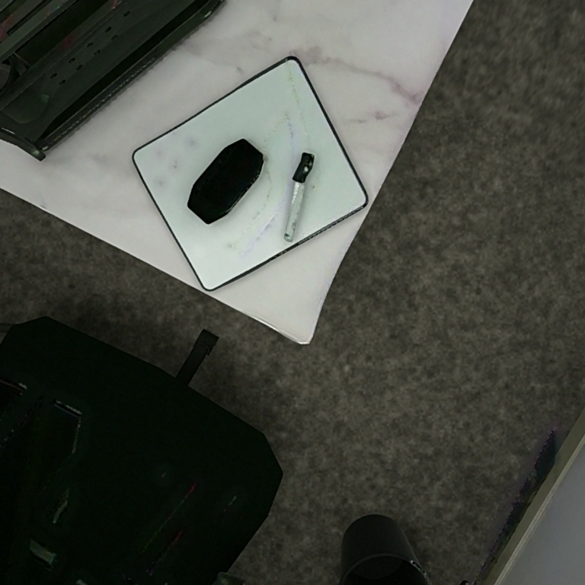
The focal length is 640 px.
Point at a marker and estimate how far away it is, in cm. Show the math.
Position in the image: (298, 195)
Opposite edges: (289, 242), (299, 182)
Size in the image = √((299 - 289)² + (242 - 182)²) = 61 px
Physical size ≈ 7.9 cm
Depth = focal length · physical size / size in the image = 640 · 7.9 / 61 = 82.9 cm
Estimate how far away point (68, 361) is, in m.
1.132
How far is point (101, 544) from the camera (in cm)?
115.1
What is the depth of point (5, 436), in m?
1.140
